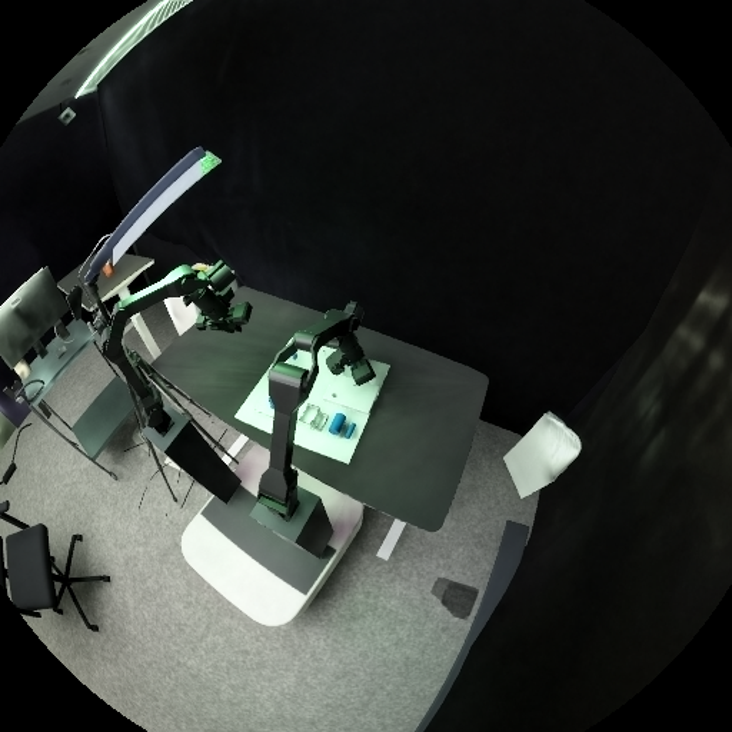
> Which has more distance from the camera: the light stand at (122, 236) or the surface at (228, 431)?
The surface at (228, 431).
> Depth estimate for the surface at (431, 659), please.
90 cm.
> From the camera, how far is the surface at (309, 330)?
58 cm.
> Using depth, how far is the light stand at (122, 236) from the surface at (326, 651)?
181 cm.
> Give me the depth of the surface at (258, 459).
133 cm.
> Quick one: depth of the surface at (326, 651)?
93 cm.
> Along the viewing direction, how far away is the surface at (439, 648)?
94 cm.
